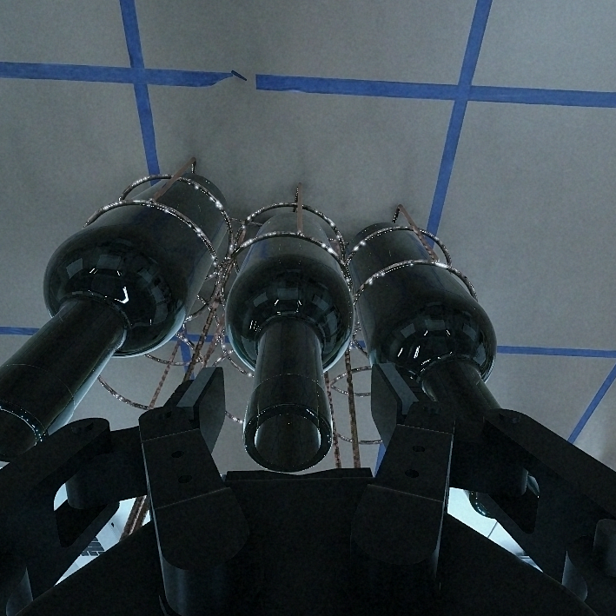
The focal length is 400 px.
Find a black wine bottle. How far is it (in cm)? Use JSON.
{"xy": [281, 337], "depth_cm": 16.7}
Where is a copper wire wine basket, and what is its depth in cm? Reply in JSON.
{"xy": [230, 259], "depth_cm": 24.7}
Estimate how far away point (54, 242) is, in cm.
36.7
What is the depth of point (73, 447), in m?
0.093
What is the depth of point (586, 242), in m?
0.363
